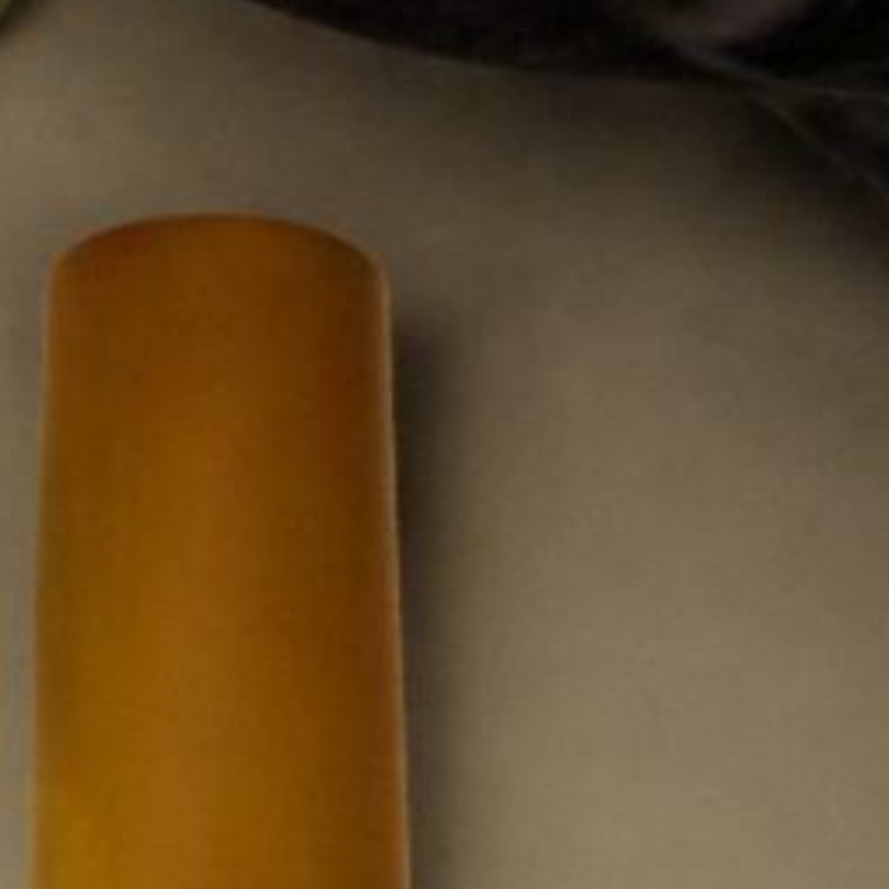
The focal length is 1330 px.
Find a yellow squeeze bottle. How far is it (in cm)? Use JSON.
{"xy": [281, 712], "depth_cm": 11.2}
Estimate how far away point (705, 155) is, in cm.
16.1
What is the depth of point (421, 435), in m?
0.15
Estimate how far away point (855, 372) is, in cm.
15.5
